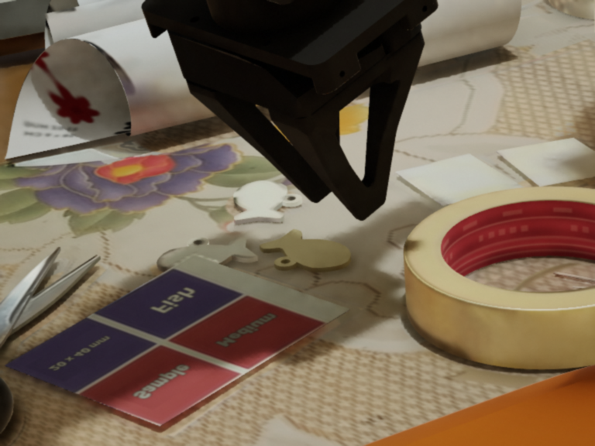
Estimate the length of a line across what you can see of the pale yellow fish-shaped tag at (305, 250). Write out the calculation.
Physical size ~ 3.9 cm
Endpoints: (259, 248), (350, 252)
Size in the image = sqrt((350 - 259)**2 + (252 - 248)**2) = 91 px
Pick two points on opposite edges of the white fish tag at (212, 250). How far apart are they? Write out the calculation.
Physical size ~ 3.6 cm
Endpoints: (159, 257), (246, 247)
Size in the image = sqrt((246 - 159)**2 + (257 - 247)**2) = 88 px
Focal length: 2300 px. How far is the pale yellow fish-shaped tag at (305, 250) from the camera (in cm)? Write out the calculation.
Depth = focal length * physical size / size in the image = 2300 * 3.9 / 91 = 98.6 cm
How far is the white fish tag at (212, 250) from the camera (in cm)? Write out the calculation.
Depth = focal length * physical size / size in the image = 2300 * 3.6 / 88 = 94.1 cm
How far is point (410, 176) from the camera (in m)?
1.008
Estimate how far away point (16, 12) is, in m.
1.216
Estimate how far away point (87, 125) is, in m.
1.084
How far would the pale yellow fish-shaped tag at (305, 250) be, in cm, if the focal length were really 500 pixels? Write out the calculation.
Depth = focal length * physical size / size in the image = 500 * 3.9 / 91 = 21.4 cm
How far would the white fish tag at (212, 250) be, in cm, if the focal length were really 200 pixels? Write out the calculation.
Depth = focal length * physical size / size in the image = 200 * 3.6 / 88 = 8.2 cm
